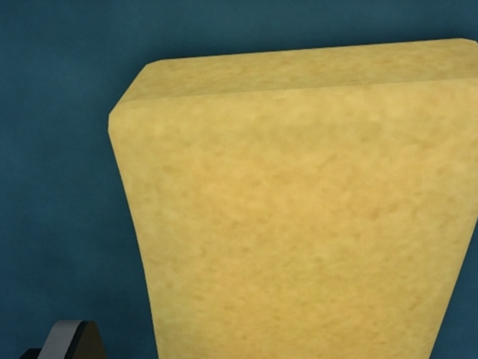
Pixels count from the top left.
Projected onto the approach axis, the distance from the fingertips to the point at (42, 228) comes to 3.4 centimeters.
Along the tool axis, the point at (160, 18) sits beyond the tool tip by 3.4 centimeters.
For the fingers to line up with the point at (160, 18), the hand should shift 3.0 centimeters left.
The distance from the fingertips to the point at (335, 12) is 7.1 centimeters.
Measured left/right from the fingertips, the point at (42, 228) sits 7.2 centimeters left.
